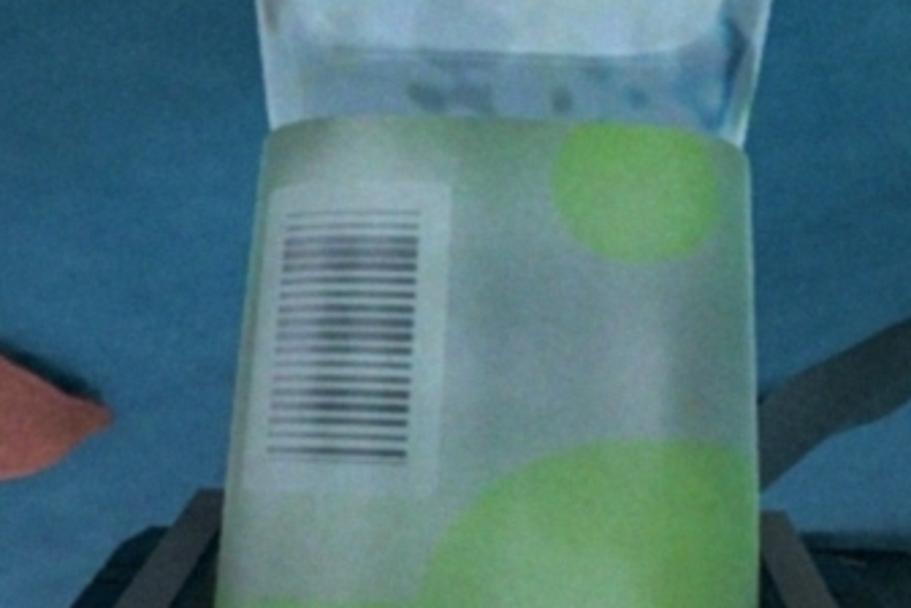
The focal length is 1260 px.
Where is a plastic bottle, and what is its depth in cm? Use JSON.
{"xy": [505, 166], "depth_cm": 12.8}
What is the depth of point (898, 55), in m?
0.240
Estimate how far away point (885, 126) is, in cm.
25.9
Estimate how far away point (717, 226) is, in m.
0.130
